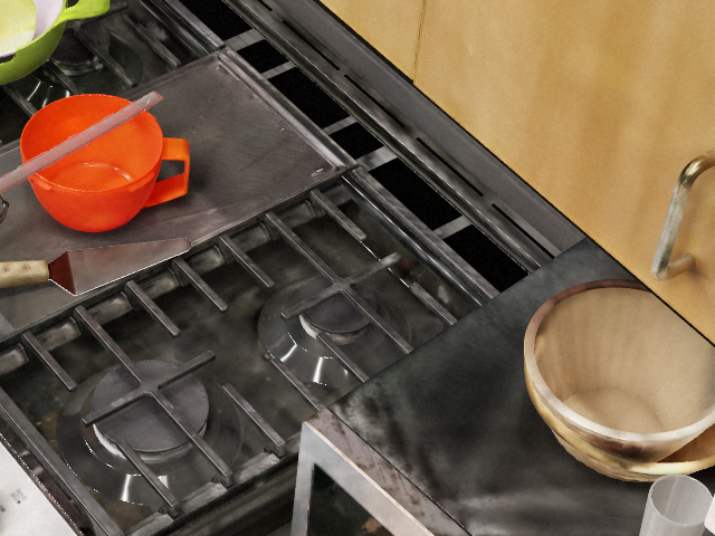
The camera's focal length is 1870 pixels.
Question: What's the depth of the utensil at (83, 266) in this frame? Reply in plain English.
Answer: It's 6.0 ft away.

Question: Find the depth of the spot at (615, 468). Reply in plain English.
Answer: 4.5 ft.

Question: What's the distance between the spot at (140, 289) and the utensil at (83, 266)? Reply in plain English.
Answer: It's about 0.2 ft.

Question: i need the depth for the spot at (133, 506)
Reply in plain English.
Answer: I'd say 5.6 ft.

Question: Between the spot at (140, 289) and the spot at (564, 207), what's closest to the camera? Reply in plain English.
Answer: That's the spot at (564, 207).

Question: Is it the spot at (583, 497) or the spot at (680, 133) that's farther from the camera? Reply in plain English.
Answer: The farther one is the spot at (583, 497).

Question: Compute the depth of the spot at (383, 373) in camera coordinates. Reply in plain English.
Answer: Maybe 4.8 ft.

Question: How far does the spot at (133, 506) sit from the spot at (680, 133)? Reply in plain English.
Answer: My estimate is 2.4 ft.

